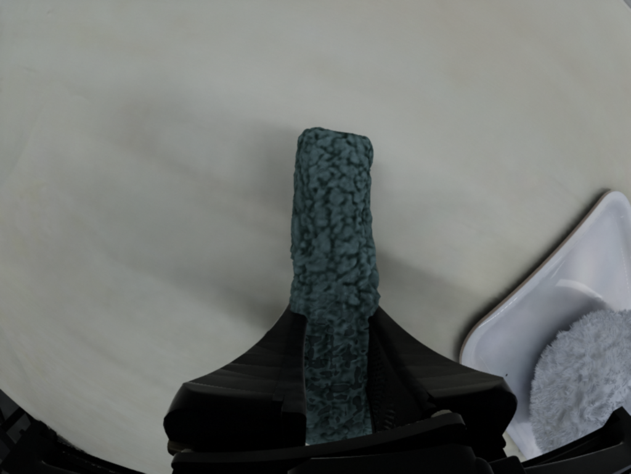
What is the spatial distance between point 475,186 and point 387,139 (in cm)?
6.3

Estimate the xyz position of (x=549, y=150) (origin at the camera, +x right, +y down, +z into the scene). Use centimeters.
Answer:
(16.1, -6.0, 16.4)

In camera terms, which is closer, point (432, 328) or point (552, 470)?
point (552, 470)

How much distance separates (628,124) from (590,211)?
0.338 feet

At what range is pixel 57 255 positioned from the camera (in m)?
0.19

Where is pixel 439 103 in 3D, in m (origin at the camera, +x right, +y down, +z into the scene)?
(0.074, -0.079, 0.161)

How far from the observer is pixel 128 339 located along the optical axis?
0.20 m

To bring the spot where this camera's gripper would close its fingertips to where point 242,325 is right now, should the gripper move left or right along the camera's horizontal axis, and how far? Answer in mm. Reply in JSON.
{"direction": "left", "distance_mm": 55}

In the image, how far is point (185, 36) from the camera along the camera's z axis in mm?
153

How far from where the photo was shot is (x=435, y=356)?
0.07 m

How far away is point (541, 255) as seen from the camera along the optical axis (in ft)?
0.59

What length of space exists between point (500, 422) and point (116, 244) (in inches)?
8.87

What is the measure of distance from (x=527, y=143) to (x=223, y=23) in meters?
0.21

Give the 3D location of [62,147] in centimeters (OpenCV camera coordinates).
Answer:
(-18.7, -6.6, 16.8)

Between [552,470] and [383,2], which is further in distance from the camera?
[383,2]

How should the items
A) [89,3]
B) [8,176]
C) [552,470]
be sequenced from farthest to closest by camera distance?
[8,176] → [89,3] → [552,470]

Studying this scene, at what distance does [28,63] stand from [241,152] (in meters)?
0.23

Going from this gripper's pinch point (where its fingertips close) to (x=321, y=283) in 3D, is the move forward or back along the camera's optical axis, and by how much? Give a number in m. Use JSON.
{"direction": "back", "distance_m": 0.017}

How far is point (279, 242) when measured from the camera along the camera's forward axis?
181 millimetres

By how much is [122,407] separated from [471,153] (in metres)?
0.35

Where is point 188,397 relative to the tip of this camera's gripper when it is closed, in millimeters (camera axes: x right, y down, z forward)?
(-30, -5, -71)

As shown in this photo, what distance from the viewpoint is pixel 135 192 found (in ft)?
0.57

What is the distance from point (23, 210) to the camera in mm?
179

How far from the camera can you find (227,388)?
0.178 feet

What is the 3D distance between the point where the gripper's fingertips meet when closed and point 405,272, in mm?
82

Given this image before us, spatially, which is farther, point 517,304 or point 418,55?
point 517,304

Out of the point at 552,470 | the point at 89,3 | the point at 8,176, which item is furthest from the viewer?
the point at 8,176
